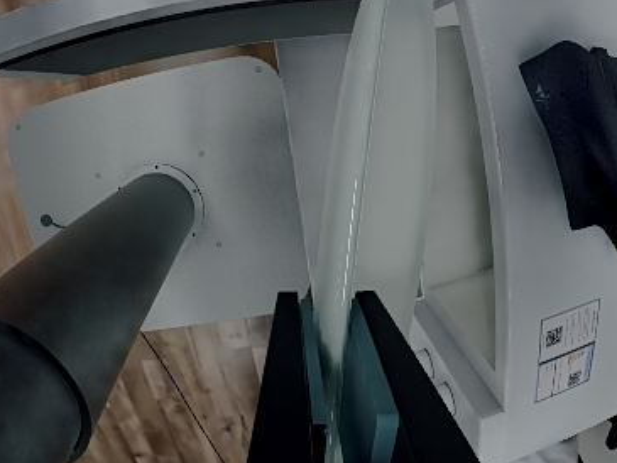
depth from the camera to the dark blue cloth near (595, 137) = 250 mm
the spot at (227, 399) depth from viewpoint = 1492 mm
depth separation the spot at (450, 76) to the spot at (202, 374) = 984 mm
